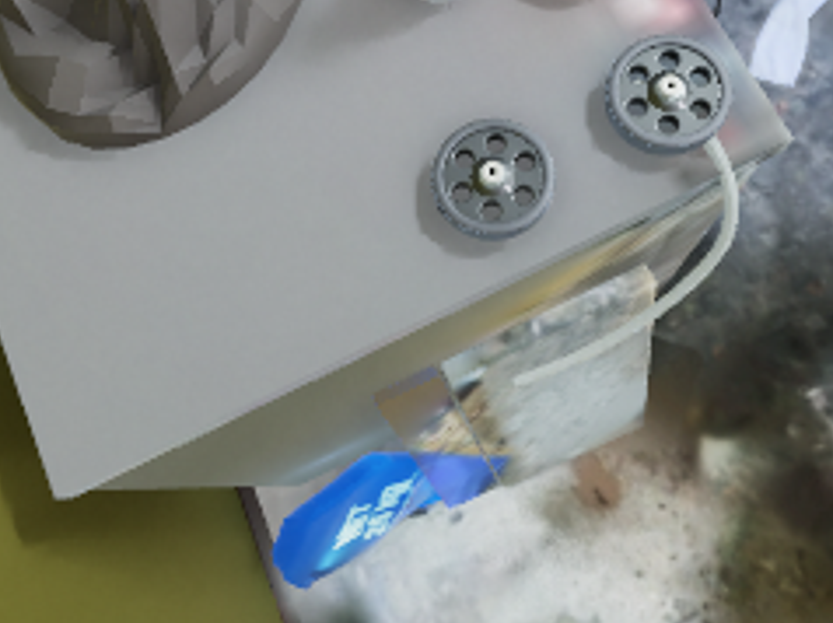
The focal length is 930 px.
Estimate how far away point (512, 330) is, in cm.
57.3
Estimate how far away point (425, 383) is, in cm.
56.1
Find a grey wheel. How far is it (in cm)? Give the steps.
Position in the image: (666, 96)
Endpoints: (606, 96), (731, 96)
Apparent size = 731 - 606 = 125 px
True size ≈ 5.4 cm
Depth = focal length * true size / apparent size = 930 * 5.4 / 125 = 40.2 cm
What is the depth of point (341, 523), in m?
0.731
